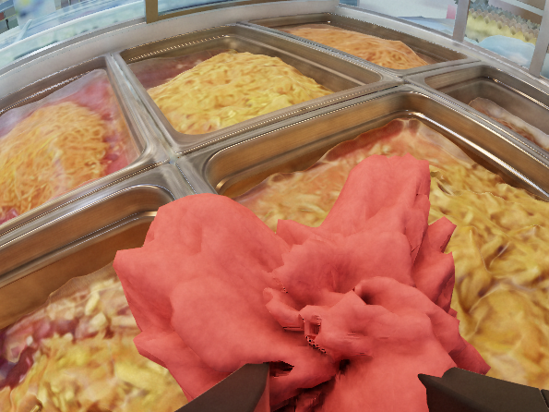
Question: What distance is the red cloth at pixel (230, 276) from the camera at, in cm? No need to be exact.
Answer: 7

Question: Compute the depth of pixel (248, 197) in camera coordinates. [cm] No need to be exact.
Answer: 29

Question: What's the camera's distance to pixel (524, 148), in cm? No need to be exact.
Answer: 26

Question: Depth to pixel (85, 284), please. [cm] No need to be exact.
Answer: 23

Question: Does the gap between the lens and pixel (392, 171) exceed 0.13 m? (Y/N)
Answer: N

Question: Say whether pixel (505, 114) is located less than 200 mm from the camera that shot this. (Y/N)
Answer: N

